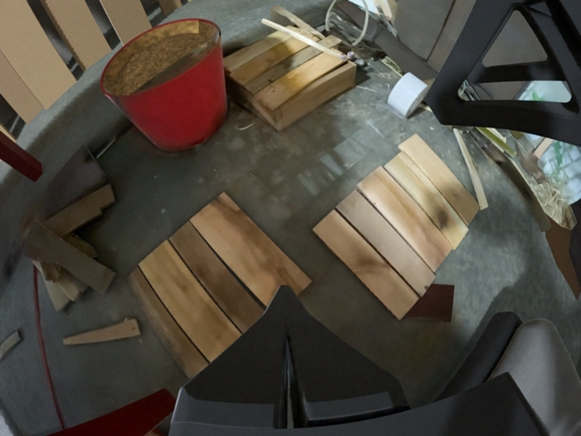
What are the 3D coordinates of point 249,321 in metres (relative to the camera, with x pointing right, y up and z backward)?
(-0.064, -0.161, -0.369)

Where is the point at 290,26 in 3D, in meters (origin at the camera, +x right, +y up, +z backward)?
(0.001, 0.476, -0.501)

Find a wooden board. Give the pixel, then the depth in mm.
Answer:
(298, 78), 448 mm

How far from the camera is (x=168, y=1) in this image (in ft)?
2.154

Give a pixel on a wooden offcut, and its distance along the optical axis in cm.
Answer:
(42, 250), 33.2 cm

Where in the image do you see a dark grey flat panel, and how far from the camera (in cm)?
[80,178], 42.7 cm

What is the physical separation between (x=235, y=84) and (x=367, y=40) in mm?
374

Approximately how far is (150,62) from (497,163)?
80.0 cm

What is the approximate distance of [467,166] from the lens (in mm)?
476

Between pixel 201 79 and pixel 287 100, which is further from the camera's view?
pixel 287 100

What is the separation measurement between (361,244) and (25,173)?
85.8cm

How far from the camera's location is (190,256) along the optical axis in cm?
39.9

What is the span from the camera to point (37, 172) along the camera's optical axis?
1.442 ft

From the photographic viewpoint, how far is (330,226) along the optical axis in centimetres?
42.0

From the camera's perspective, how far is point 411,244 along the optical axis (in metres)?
0.412

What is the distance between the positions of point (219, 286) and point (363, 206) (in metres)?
0.281

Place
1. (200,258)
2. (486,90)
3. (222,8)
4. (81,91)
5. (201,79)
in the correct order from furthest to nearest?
(222,8)
(81,91)
(486,90)
(200,258)
(201,79)

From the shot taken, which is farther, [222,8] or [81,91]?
[222,8]

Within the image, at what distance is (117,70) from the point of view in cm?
34.7

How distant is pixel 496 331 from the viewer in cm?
28.8
